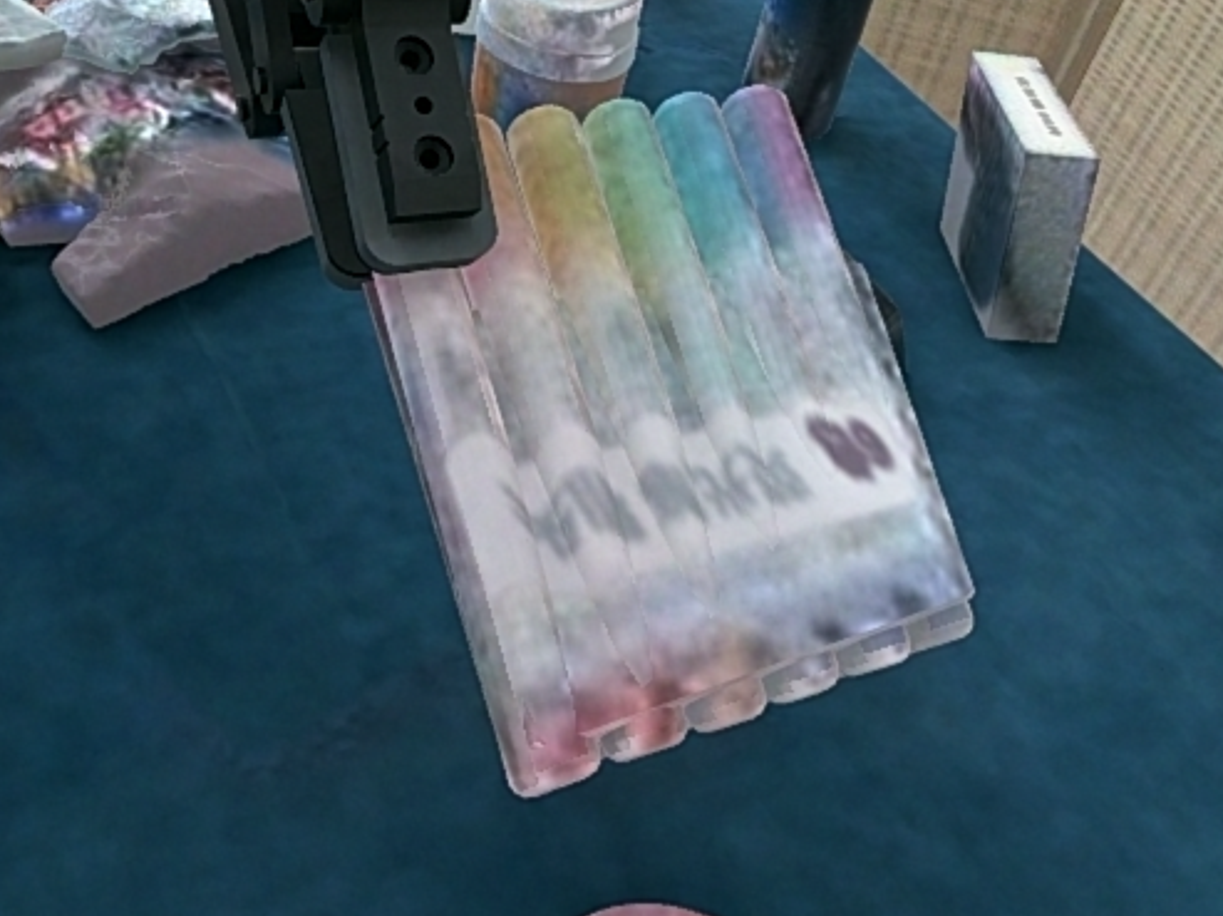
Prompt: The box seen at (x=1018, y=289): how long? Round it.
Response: I'd put the box seen at (x=1018, y=289) at 5 in.

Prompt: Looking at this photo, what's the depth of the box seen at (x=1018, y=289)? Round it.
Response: The box seen at (x=1018, y=289) sits about 21 in away.

